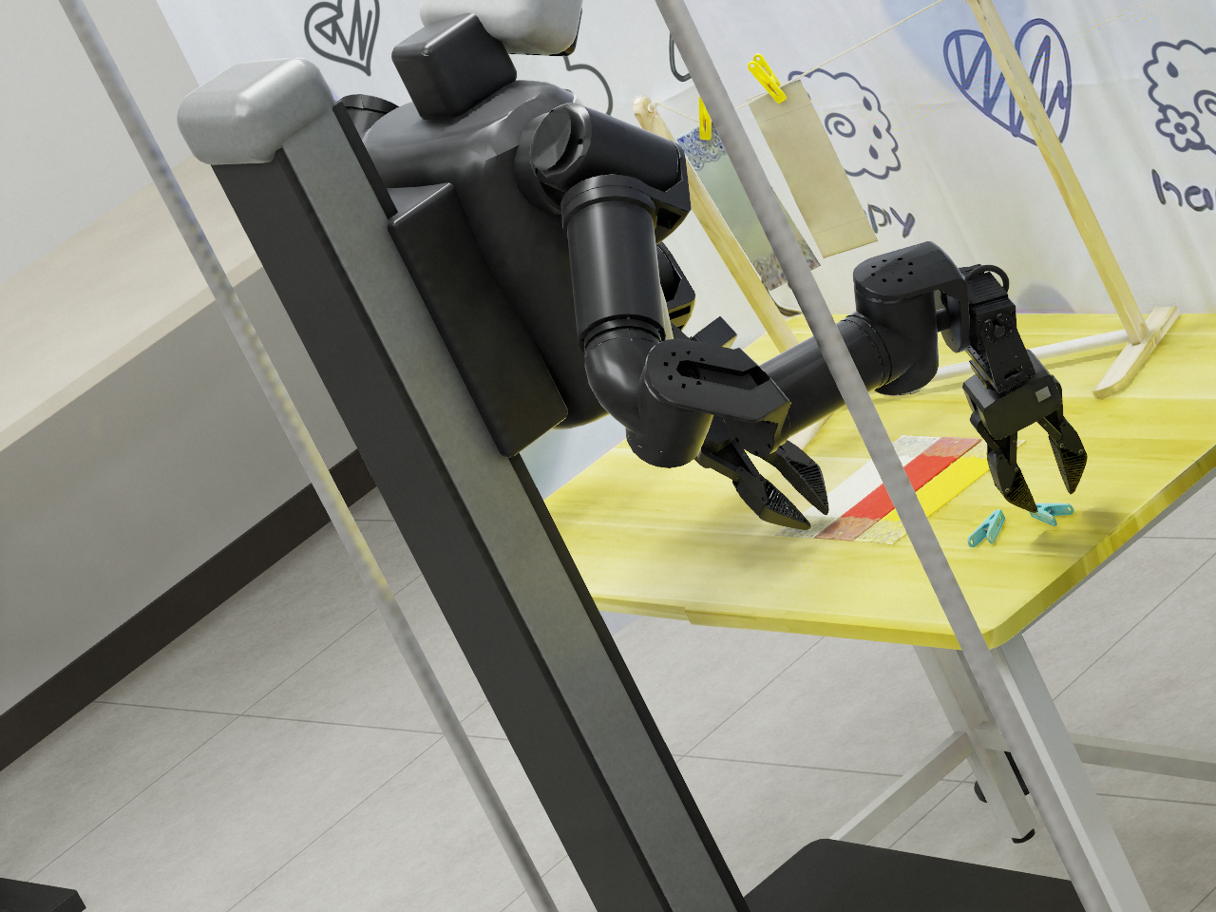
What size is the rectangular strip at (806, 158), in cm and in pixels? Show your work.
Actual size ≈ 18.7 cm
Edge pixels: (780, 103), (850, 249)
Size in pixels = √((850 − 780)² + (249 − 103)²) = 162 px
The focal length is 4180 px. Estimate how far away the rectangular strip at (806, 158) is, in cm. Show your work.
Distance = focal length × actual size / size in pixels = 4180 × 18.7 / 162 = 482.5 cm
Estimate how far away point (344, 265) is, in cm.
414.6
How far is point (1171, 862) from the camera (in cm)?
512.3
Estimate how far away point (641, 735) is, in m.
4.367
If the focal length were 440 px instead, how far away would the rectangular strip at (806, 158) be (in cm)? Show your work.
Distance = focal length × actual size / size in pixels = 440 × 18.7 / 162 = 50.8 cm
